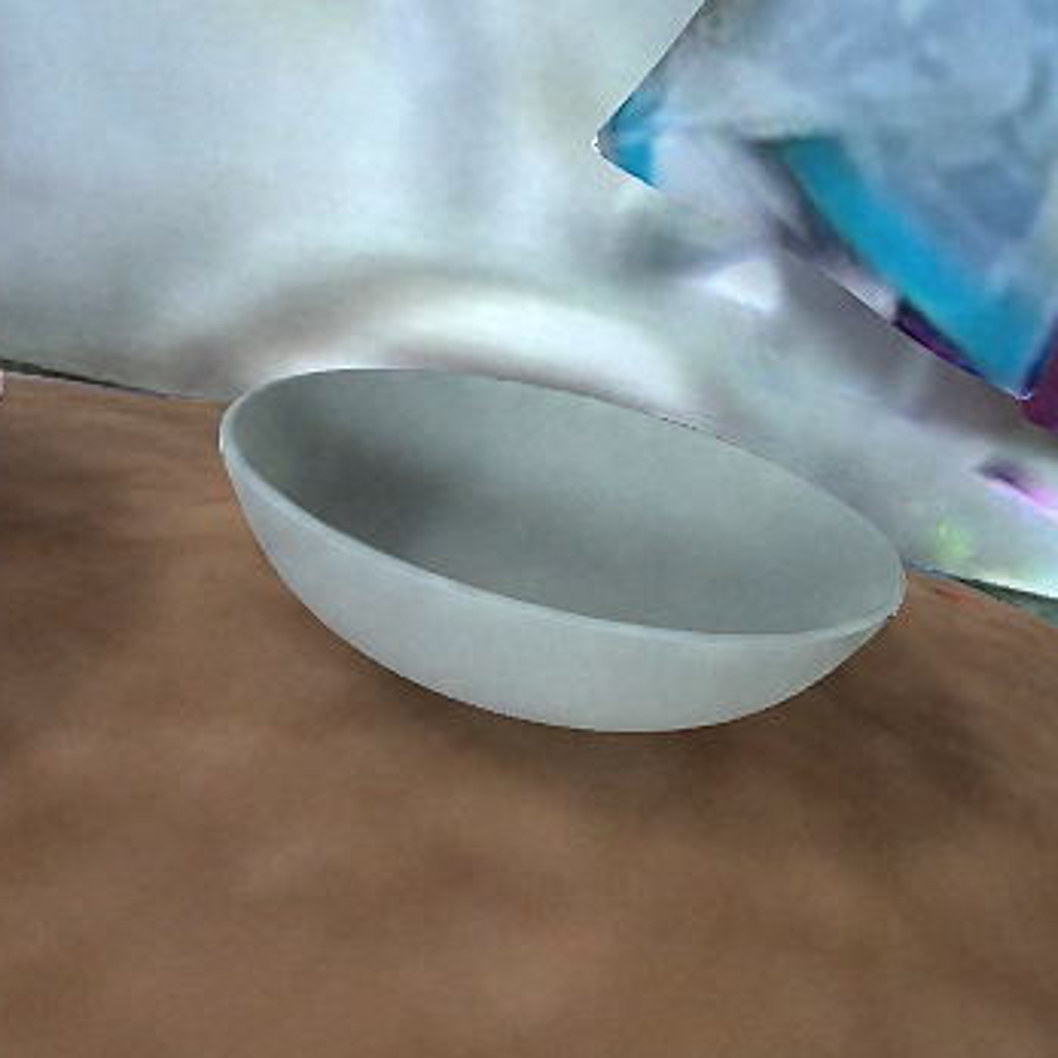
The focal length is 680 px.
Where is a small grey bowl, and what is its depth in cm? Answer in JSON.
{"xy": [477, 495], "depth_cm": 18.4}
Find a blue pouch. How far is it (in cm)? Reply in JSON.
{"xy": [900, 77], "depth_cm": 18.0}
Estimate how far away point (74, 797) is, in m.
0.083
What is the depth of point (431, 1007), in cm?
7.1
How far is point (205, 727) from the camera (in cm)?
9.8
